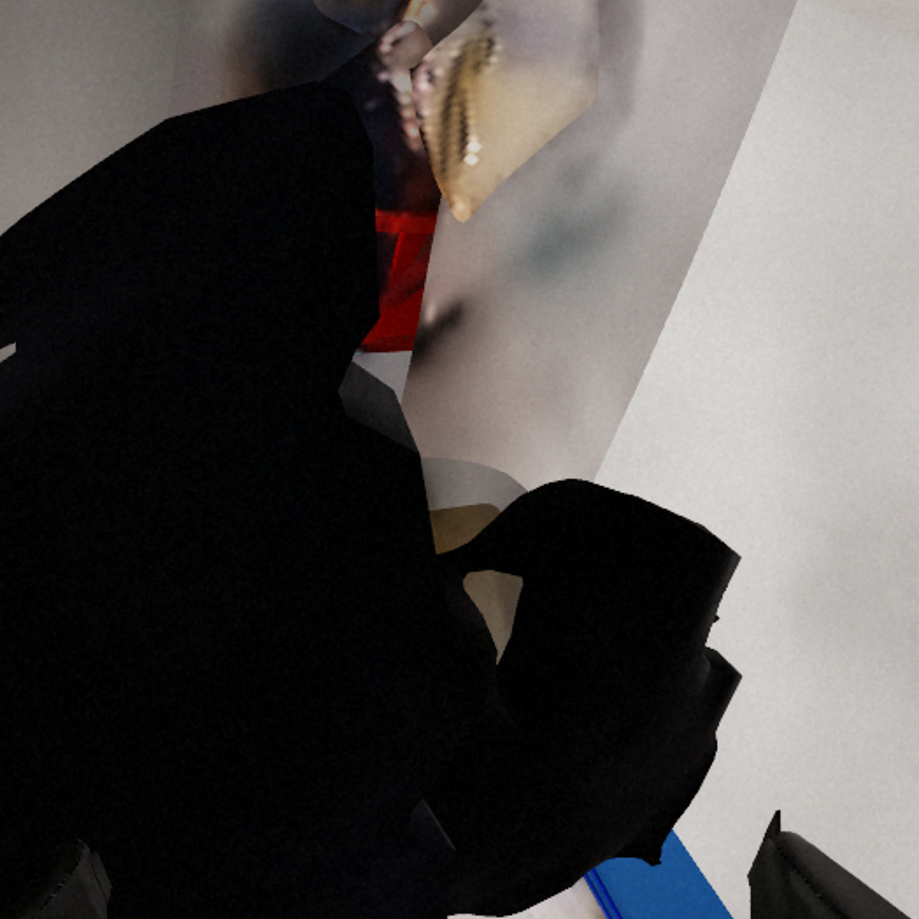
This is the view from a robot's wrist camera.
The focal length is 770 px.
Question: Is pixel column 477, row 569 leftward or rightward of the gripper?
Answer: Measured against the claw, pixel column 477, row 569 lies right.

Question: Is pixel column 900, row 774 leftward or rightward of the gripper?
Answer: Measured against the claw, pixel column 900, row 774 lies right.

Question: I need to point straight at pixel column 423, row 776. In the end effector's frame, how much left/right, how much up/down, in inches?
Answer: To center pixel column 423, row 776 on the tool axis, the gripper moves 0.1 in left and 1.2 in down.

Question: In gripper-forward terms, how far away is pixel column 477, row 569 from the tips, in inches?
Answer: In the pointing direction, the distance still to close between the jaws and pixel column 477, row 569 is 8.4 in.

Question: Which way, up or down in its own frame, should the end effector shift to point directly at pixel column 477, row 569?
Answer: For pointing at pixel column 477, row 569, the required vertical shift in the gripper frame is down.

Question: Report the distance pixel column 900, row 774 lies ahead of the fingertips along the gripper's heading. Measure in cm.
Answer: Depth-wise, along the approach, pixel column 900, row 774 lies in front of the fingers by 22.6 cm.

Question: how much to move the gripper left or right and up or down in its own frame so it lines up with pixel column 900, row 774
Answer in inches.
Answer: In gripper coordinates, pointing the fingers straight at pixel column 900, row 774 calls for a shift of 11.3 in right and 9.8 in down.

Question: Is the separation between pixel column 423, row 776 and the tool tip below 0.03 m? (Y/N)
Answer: N

